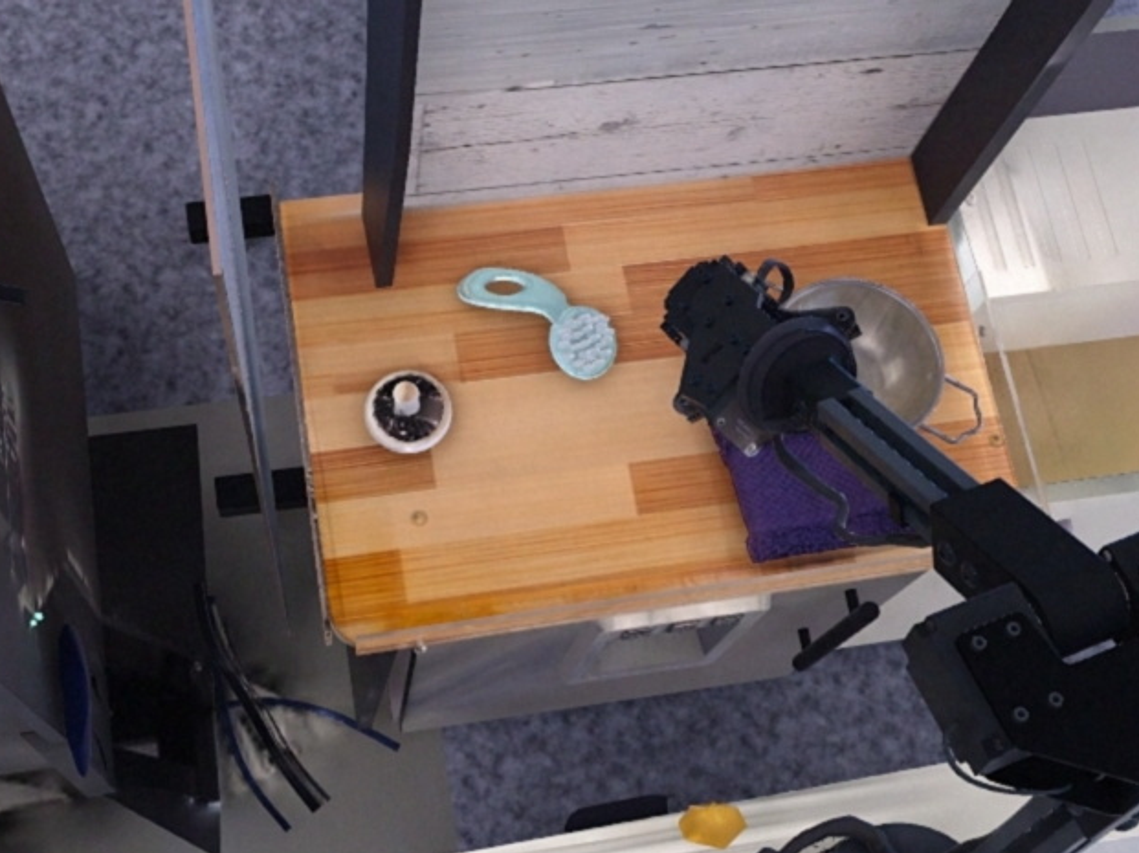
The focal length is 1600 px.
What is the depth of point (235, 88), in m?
1.568
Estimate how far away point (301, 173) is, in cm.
154.4
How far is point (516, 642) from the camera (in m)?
1.056
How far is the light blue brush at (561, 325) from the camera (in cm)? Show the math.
True size ≈ 9.4 cm
Opposite edges: (480, 269), (612, 361)
Size in pixels = √((612 - 480)² + (361 - 269)²) = 161 px
Distance from the camera = focal length × true size / size in pixels = 1600 × 9.4 / 161 = 93.4 cm
